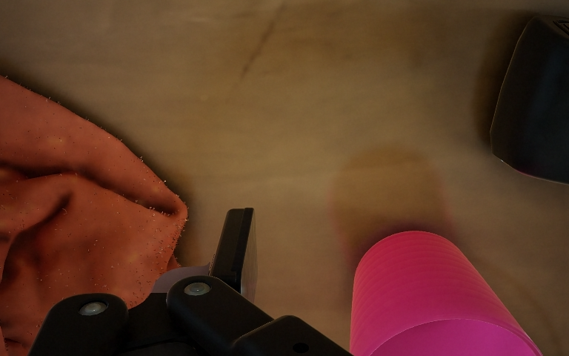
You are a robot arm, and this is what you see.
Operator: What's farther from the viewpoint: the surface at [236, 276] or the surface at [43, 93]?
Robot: The surface at [43, 93]
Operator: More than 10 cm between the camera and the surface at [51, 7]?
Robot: Yes
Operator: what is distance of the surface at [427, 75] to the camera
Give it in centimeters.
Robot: ~26.0 cm
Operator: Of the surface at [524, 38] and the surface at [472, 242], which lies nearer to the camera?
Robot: The surface at [524, 38]
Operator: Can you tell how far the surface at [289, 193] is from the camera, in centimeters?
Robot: ~28.5 cm
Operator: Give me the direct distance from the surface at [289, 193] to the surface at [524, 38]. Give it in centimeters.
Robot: ~12.4 cm
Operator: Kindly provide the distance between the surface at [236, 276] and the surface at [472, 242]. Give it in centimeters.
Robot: ~20.3 cm
